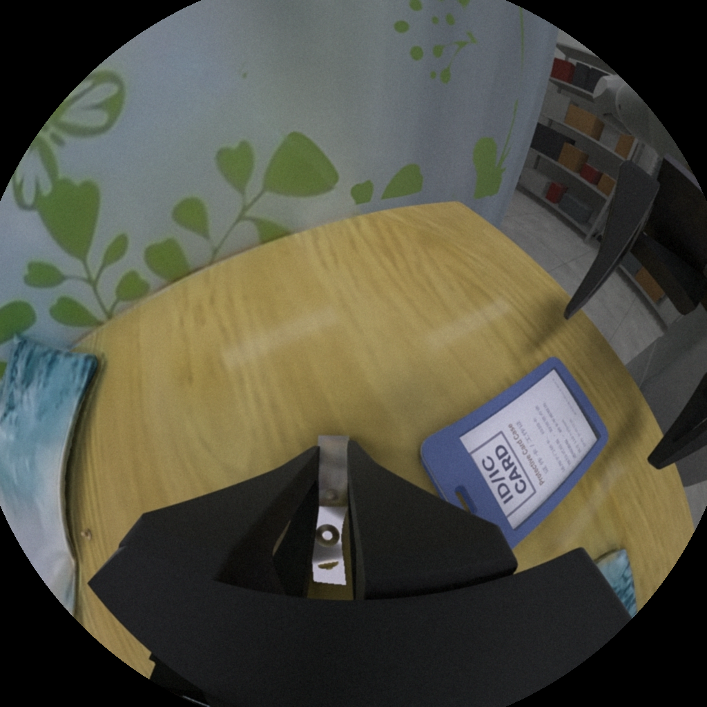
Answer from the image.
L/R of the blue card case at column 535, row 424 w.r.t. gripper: Right.
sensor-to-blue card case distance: 11.0 centimeters.
